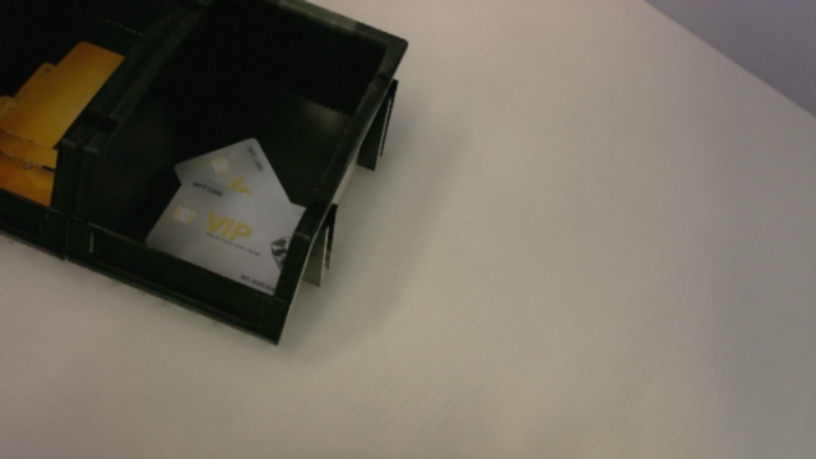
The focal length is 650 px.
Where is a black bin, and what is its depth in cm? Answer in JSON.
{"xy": [290, 63], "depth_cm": 41.6}
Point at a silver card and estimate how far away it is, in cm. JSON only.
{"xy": [233, 160], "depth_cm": 40.7}
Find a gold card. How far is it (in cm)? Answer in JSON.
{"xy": [45, 153], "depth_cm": 38.0}
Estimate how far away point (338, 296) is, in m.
0.383
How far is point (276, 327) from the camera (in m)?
0.330
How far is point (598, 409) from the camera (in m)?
0.376
